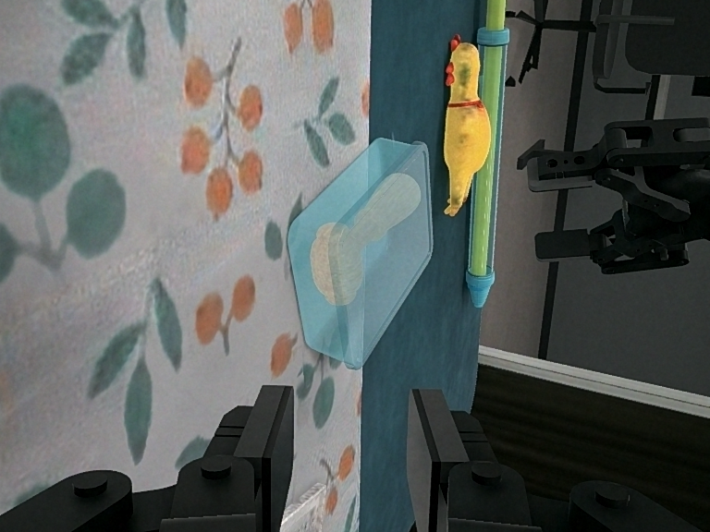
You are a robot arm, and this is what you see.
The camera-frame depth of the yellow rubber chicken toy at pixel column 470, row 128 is 60.0 centimetres.
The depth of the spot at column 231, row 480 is 10.8 centimetres.
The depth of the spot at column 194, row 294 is 32.4 centimetres.
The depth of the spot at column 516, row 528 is 8.8 centimetres.
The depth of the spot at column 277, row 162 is 37.1 centimetres.
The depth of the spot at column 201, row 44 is 29.8 centimetres.
